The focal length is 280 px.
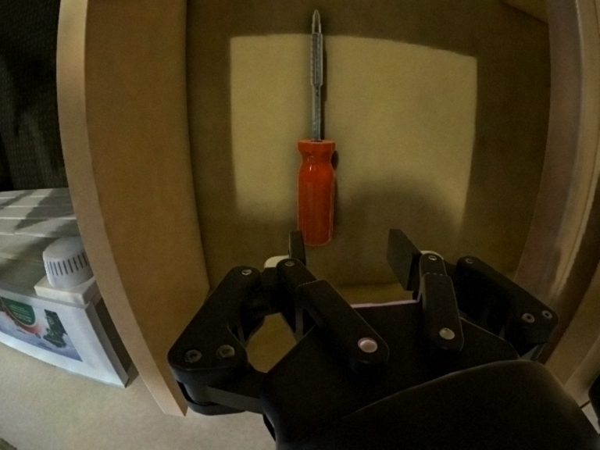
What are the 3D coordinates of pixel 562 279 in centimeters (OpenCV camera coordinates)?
(14.2, 2.9, 10.4)

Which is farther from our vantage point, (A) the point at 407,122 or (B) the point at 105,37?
(A) the point at 407,122

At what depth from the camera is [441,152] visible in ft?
0.764

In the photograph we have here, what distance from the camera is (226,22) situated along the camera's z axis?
185 mm

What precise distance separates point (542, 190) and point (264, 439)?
306 mm

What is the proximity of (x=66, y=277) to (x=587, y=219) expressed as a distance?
1.302ft

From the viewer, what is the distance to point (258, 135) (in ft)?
0.736

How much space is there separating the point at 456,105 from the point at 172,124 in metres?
0.241

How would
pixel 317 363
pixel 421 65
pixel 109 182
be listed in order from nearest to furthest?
pixel 317 363 < pixel 109 182 < pixel 421 65

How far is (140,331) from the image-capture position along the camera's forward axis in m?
0.136

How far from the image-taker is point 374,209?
25.3 cm

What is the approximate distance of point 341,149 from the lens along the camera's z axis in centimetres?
23.1

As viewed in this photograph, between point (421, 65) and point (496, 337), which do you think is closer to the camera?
point (496, 337)

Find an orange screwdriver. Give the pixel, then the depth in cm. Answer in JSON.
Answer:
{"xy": [321, 183], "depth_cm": 21.2}

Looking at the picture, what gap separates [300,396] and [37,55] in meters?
1.221

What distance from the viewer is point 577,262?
101 millimetres

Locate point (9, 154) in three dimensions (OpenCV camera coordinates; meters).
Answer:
(-1.161, -0.283, 0.678)

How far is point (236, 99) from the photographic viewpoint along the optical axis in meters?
0.212
